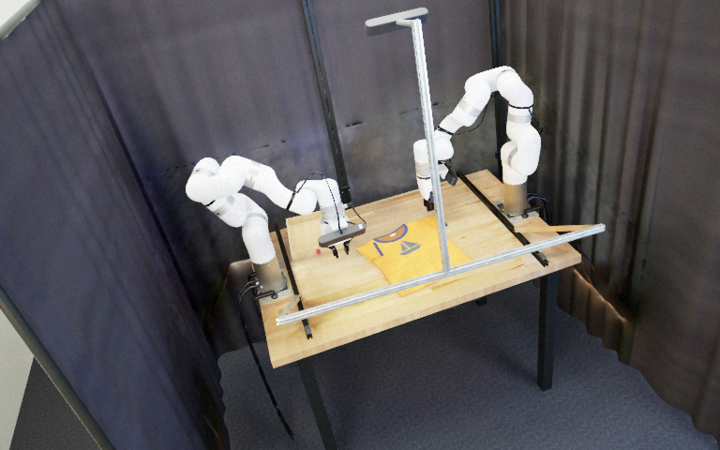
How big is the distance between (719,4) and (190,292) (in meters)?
2.434

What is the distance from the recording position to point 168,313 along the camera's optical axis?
2.149m

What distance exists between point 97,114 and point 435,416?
75.08 inches

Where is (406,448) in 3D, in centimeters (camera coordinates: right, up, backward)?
(20.4, -98.3, -243.5)

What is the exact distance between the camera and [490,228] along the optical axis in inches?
91.19

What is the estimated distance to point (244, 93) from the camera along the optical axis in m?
2.370

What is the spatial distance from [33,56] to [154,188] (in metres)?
1.005

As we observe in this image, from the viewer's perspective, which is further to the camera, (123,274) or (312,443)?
(312,443)

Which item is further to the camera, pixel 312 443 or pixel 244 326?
pixel 312 443

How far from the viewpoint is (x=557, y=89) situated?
7.880 ft

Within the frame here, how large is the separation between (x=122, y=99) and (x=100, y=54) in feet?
0.616

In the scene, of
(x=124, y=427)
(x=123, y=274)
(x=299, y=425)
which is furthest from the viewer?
(x=299, y=425)

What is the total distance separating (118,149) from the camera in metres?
2.173

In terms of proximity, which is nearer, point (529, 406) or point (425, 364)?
point (529, 406)

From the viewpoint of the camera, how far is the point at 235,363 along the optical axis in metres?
3.015

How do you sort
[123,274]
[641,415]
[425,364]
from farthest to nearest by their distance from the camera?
1. [425,364]
2. [641,415]
3. [123,274]

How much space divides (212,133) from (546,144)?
1525 mm

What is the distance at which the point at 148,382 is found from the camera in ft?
5.379

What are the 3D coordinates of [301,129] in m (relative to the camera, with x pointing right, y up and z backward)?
(-0.268, 0.436, -2.535)

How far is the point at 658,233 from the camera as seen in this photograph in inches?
83.90

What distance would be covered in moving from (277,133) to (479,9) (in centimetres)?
107.0

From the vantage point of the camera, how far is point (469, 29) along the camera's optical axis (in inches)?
99.59

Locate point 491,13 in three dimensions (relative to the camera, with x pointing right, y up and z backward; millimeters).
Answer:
(587, 942, -2467)
